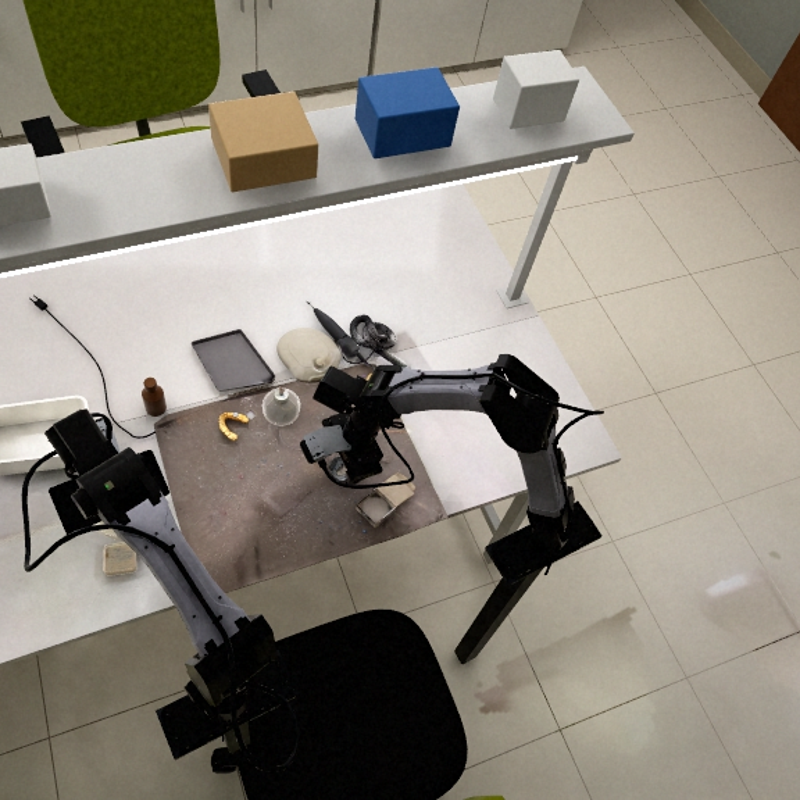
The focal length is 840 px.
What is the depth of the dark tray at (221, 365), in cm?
171.1
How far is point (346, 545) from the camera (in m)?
1.505
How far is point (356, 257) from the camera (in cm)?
186.4
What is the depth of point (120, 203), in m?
1.139
